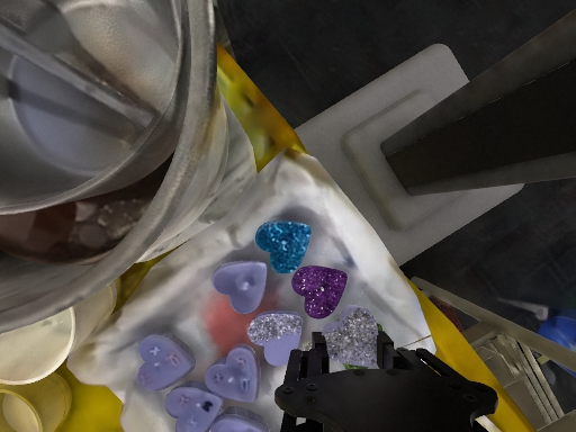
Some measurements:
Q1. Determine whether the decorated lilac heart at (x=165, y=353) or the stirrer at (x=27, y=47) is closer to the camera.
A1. The stirrer, it seems.

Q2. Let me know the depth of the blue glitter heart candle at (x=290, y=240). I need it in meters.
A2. Around 0.211 meters.

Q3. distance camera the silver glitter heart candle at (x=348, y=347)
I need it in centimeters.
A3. Approximately 19.1 centimeters.

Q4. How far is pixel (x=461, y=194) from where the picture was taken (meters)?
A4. Maybe 0.865 meters.

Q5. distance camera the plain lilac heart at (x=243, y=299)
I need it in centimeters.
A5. Approximately 21.0 centimeters.

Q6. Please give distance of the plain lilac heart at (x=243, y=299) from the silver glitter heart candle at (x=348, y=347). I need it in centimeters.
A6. I get 7.4 centimeters.

